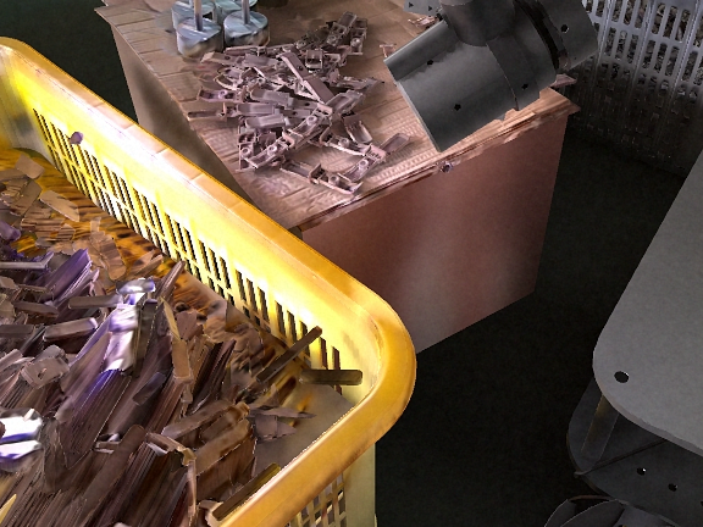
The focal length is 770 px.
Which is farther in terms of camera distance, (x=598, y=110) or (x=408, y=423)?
(x=598, y=110)

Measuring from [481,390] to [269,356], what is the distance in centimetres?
35.1

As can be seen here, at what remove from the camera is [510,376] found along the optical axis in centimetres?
106.7

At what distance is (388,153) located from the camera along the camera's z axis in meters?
0.871

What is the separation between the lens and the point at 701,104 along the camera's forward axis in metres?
1.223

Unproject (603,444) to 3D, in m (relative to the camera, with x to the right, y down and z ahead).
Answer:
(0.249, 0.179, 0.769)

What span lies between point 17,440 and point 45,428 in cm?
2.3

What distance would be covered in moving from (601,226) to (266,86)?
61.2cm

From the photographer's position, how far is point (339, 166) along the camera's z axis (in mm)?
864

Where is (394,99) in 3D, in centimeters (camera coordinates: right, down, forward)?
(5.3, -20.3, 95.7)

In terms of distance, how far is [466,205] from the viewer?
942mm

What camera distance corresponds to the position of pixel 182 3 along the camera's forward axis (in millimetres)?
1062

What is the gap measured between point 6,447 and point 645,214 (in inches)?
40.60

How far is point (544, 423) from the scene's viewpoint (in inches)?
39.98

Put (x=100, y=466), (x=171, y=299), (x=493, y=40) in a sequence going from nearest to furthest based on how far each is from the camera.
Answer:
(x=493, y=40), (x=100, y=466), (x=171, y=299)

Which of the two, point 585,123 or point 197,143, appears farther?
point 585,123

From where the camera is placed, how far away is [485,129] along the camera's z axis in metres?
0.898
